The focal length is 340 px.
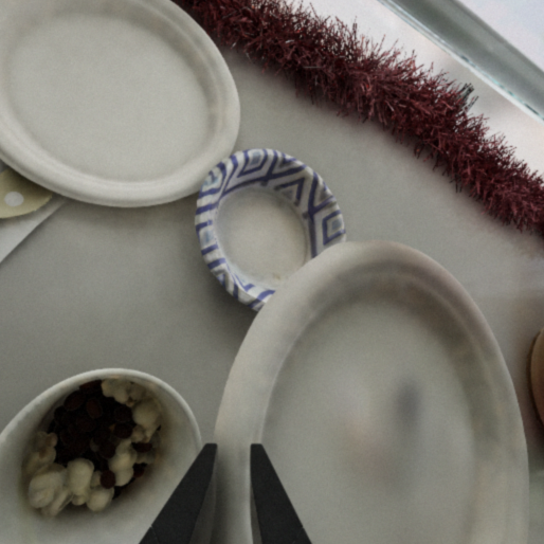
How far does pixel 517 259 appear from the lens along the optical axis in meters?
0.527

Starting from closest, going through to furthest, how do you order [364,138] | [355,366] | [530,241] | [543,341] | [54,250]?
[355,366] → [54,250] → [364,138] → [543,341] → [530,241]

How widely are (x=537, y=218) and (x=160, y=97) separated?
54.1 centimetres

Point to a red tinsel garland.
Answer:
(377, 83)

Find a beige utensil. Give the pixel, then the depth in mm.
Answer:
[17, 183], 239 mm

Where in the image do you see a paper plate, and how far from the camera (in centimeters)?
(48,66), 26.6 centimeters

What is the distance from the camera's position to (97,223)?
0.264 metres

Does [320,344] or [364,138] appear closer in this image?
[320,344]

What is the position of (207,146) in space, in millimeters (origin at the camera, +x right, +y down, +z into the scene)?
(-61, -118, 311)

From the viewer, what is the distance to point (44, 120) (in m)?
0.258

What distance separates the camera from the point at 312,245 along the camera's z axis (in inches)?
13.58

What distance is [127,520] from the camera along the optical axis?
0.175 m

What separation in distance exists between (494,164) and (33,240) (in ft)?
1.826

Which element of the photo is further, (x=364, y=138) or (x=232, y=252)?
(x=364, y=138)

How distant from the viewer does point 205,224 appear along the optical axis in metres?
0.263

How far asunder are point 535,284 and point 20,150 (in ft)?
2.178

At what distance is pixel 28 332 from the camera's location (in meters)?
0.229

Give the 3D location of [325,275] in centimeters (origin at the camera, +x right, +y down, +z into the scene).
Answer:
(2.5, 0.2, 16.0)

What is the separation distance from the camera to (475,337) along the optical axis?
0.229 m

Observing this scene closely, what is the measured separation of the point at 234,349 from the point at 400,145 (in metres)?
0.351
